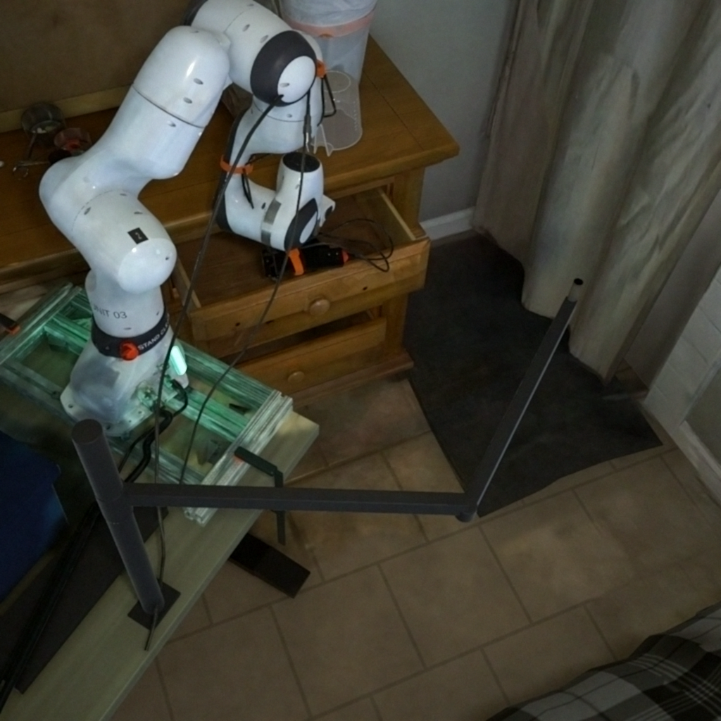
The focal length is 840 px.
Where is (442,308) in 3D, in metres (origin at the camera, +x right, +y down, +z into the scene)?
(0.260, -0.166, 2.671)

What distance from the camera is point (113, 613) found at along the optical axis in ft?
4.162

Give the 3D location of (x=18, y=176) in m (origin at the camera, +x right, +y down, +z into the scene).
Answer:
(-0.685, -0.369, 1.690)

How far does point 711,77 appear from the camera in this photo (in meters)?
1.733

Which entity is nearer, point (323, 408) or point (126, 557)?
point (126, 557)

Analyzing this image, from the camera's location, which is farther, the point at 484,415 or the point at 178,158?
the point at 484,415

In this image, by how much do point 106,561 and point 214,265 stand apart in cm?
80.5

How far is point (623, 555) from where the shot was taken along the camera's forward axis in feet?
7.204

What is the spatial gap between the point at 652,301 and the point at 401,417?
2.466 ft

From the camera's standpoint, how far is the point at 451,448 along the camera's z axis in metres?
2.361

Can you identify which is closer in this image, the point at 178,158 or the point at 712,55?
the point at 178,158

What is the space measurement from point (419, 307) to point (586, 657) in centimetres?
114.7

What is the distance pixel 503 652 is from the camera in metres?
2.030

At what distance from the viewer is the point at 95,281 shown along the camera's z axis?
3.994ft

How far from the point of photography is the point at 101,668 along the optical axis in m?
1.220

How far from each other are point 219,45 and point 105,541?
757 millimetres

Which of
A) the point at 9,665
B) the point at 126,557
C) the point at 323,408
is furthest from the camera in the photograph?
the point at 323,408

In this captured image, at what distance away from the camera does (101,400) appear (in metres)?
1.366

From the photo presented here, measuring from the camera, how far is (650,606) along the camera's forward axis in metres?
2.115

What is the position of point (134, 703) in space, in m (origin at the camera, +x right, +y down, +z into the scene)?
(-0.517, 0.783, 1.924)

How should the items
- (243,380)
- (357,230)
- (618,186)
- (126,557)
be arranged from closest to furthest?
(126,557), (243,380), (357,230), (618,186)

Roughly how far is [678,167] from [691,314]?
42.4 cm

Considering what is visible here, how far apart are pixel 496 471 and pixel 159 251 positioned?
141.5cm
